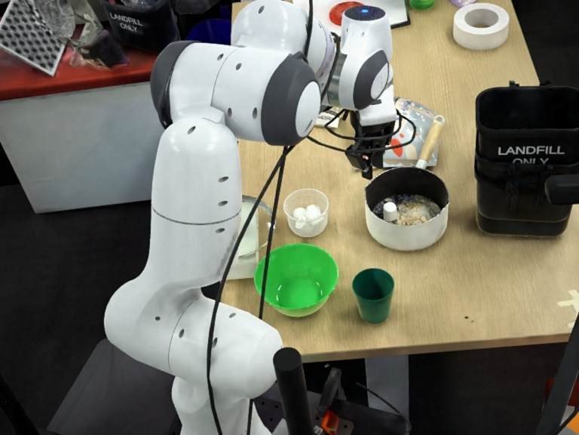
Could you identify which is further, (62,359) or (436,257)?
(62,359)

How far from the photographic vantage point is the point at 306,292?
1.657m

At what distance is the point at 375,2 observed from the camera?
89.77 inches

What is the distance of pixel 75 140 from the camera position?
2706 millimetres

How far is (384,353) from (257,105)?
2.323ft

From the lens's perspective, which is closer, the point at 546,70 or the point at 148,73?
the point at 148,73

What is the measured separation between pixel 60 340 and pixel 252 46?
1.733m

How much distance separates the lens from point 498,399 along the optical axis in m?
2.289

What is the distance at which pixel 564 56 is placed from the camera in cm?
325.6

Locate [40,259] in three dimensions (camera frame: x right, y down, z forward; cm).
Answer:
(-81.0, 13.6, 281.1)

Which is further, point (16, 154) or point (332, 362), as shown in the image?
point (16, 154)

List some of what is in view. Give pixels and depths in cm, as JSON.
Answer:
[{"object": "dark green cup", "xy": [376, 282], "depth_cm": 159.5}, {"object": "landfill bin", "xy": [541, 116], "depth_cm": 159.9}, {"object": "white pot", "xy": [404, 232], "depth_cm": 165.8}, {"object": "white tape roll", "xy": [473, 38], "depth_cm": 209.1}, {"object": "green bowl", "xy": [293, 285], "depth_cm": 167.3}]

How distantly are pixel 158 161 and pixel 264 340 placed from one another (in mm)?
260

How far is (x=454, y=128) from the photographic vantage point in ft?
6.341

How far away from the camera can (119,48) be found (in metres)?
2.536

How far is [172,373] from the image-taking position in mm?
1124

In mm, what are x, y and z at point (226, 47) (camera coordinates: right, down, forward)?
(-77, -206, 1053)

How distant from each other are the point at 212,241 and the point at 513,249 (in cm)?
83.7
